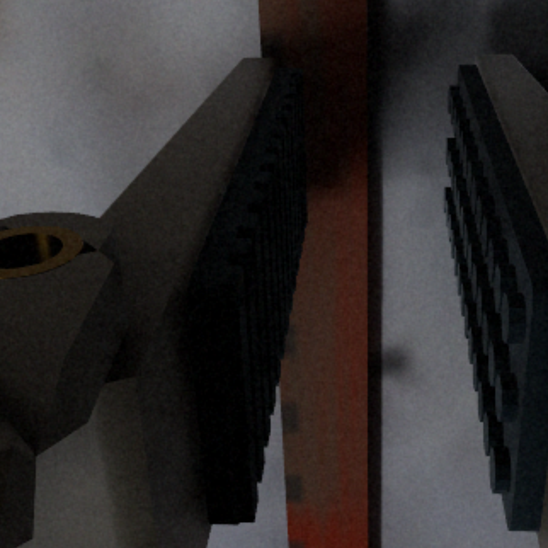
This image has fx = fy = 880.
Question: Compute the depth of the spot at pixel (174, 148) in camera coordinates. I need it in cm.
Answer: 7.3

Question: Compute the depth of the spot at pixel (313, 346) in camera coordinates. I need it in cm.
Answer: 12.1

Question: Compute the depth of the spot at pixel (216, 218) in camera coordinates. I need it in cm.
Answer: 6.2

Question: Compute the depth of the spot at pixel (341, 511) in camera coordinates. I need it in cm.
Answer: 13.4

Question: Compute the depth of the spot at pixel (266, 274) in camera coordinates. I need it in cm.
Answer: 6.7

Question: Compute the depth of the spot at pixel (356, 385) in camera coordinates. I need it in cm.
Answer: 12.3

